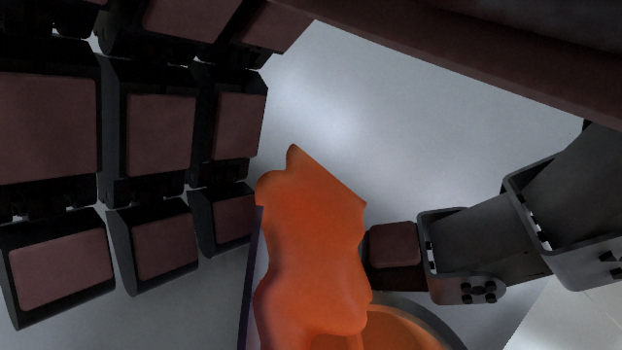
Depth estimate for the point at 578,271, please. Don't use digits.
Ten centimetres.
what is distance between the point at 141,3 and the point at 578,271
Don't use digits.
Fifteen centimetres.
Could you estimate how far the point at 201,55 is from the camera? Don't use digits.
Thirteen centimetres.
From where the camera stands, is the point at 267,16 or the point at 141,3 closer?
The point at 141,3.
